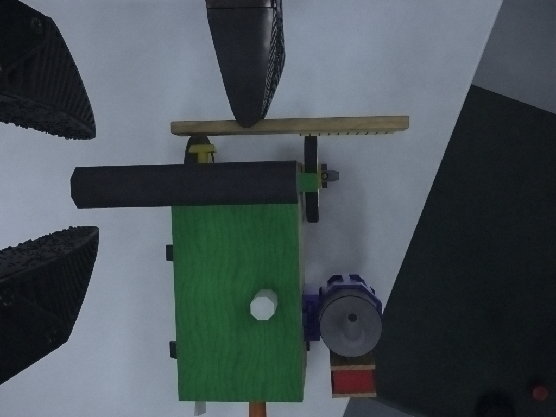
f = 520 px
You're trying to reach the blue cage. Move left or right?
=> I'd say right.
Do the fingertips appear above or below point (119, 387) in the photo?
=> The fingertips appear above point (119, 387) in the photo.
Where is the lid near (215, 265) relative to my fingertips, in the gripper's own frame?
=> You'd move 1.4cm right, 6.3cm down and 17.2cm forward.
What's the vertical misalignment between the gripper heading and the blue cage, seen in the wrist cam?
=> Estimate: 9.2cm down.
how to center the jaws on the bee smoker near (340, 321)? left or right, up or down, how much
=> Correction is 10.4cm right and 9.7cm down.
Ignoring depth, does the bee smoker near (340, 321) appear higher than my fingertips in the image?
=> No.
